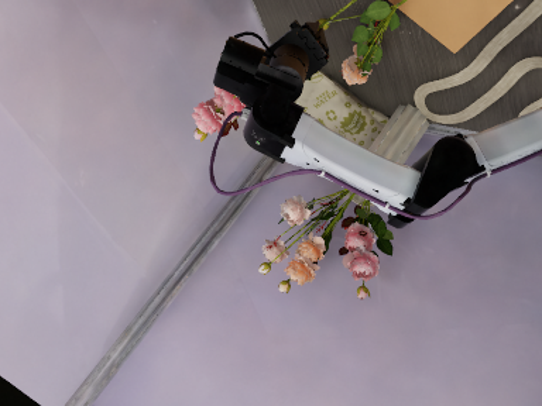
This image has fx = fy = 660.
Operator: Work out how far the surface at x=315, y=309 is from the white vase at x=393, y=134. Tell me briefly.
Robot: Around 0.40 m, point to point.
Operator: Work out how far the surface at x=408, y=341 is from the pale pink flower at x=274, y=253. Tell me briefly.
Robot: Around 0.31 m, point to point.
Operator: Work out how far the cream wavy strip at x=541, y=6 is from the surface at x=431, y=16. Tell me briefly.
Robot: Around 0.21 m, point to point.
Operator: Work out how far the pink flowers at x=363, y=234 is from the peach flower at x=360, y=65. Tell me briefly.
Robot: Around 0.34 m, point to point.
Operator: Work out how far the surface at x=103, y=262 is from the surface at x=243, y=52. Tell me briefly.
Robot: Around 0.66 m, point to point.
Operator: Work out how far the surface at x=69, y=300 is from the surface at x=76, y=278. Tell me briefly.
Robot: Around 0.05 m, point to point.
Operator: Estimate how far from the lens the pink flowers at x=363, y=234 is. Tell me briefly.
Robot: Maybe 1.23 m.
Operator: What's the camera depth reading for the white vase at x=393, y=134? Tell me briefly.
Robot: 1.41 m or so.
